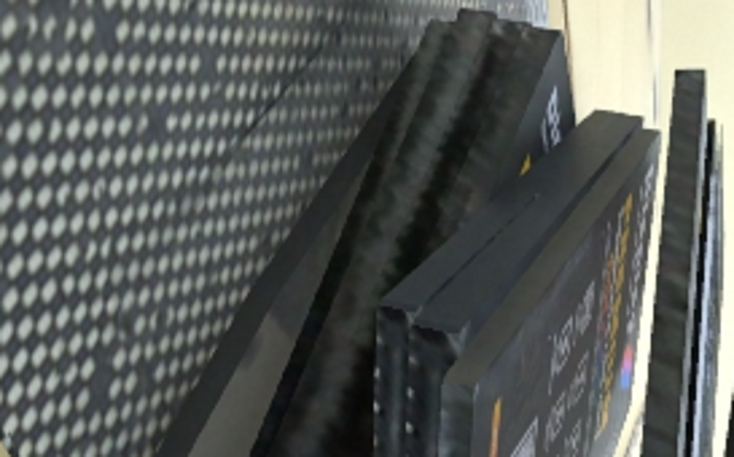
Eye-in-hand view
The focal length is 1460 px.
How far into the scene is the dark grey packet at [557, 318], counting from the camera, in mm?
353 mm
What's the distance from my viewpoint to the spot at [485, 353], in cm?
30.5 cm
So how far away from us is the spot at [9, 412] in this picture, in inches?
11.1 in
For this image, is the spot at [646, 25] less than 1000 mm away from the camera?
yes
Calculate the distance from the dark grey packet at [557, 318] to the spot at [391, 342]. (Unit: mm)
58 mm
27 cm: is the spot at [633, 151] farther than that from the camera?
yes
